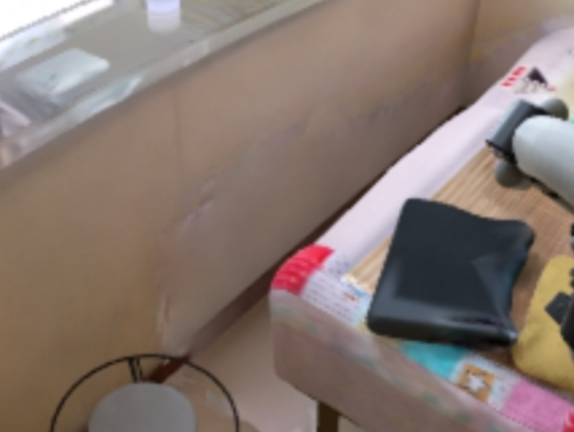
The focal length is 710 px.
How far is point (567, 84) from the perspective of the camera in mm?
1823

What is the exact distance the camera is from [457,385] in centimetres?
109.4

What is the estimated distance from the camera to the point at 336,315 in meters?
1.211

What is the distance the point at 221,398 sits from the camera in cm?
170.9

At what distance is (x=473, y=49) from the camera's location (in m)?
2.504

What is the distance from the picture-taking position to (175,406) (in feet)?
4.002

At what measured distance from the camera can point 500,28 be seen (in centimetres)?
238.4

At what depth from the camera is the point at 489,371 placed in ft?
3.589

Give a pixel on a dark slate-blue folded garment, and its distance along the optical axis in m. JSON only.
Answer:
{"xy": [435, 264], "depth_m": 1.206}
